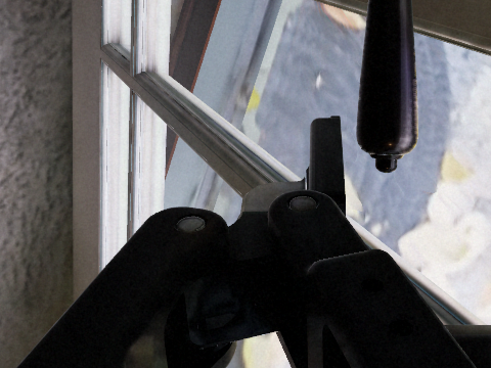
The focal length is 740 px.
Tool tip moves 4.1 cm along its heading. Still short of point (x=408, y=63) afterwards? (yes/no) Yes
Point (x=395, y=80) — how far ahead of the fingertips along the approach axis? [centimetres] Around 7.0 cm to go.
